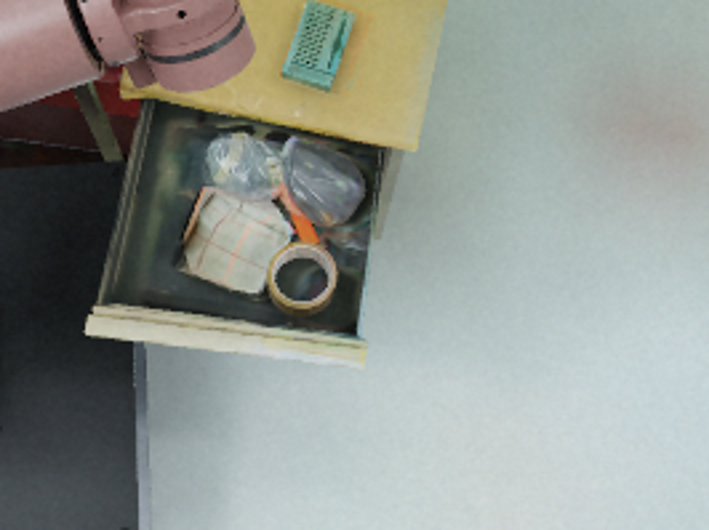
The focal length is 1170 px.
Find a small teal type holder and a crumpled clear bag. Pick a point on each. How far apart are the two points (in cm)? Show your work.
Small teal type holder: at (323, 30), depth ≈ 161.2 cm
Crumpled clear bag: at (238, 163), depth ≈ 164.4 cm
Gap across the image ≈ 22.2 cm
Depth gap = 164.4 - 161.2 = 3.2 cm
Straight-line distance = √(gap across the image² + depth gap²) = √(22.2² + 3.2²) = 22.4 cm
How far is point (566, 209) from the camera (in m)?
2.232
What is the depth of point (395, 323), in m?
2.104
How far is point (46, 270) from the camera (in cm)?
173.7
